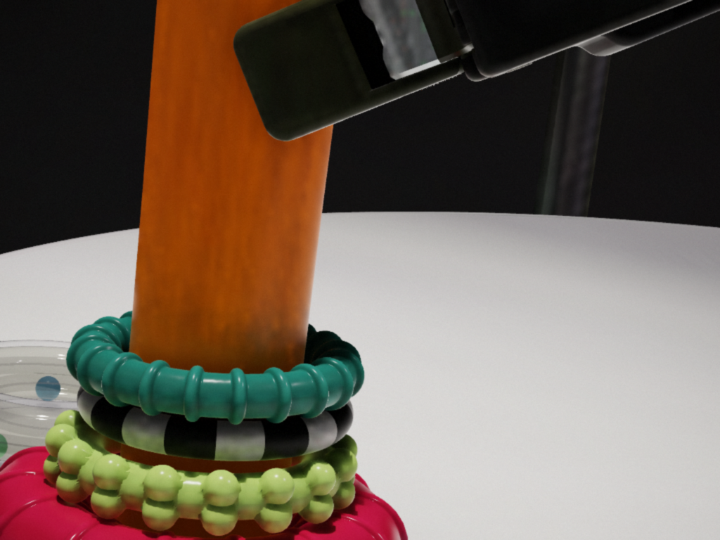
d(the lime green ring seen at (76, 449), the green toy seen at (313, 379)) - 5.1 cm
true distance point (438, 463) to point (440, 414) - 5.3 cm
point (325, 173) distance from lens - 37.3 cm
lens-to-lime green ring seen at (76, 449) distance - 36.6 cm
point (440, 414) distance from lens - 63.4 cm
